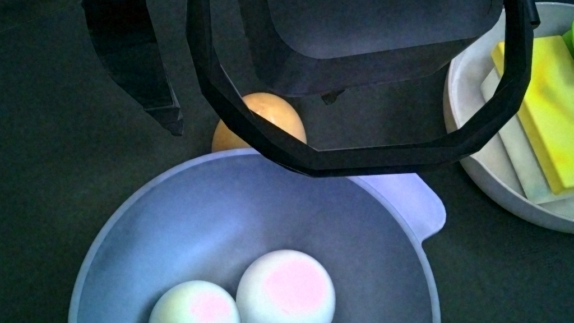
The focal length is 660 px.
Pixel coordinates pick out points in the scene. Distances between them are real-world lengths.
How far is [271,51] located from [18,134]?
20.3 centimetres

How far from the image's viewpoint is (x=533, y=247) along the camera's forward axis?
0.293 m

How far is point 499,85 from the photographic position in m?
0.126

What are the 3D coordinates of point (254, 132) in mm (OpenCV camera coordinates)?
(-6, -5, 116)

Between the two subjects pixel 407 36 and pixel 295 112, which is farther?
pixel 295 112

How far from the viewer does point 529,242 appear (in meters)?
0.294

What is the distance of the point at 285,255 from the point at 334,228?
0.085 ft

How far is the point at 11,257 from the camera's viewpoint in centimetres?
26.7

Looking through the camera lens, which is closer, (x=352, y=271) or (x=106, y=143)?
(x=352, y=271)

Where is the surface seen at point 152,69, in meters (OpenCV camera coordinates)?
(-0.046, -0.031, 0.224)

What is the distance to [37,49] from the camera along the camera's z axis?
1.024 ft

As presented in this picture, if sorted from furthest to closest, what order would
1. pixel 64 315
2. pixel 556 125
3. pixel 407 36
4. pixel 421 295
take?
pixel 556 125 > pixel 64 315 > pixel 421 295 > pixel 407 36

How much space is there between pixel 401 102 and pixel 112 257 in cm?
15.9

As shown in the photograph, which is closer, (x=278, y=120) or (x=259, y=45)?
(x=259, y=45)

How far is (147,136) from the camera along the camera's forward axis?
0.976 ft

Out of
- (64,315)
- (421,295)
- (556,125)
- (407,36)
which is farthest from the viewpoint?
(556,125)

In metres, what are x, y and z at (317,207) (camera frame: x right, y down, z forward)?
(0.012, 0.018, 0.262)

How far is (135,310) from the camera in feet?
0.819

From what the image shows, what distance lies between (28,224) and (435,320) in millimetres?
169

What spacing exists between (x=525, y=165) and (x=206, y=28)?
0.210m

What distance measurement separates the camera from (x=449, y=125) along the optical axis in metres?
0.285

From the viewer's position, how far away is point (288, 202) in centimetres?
26.4
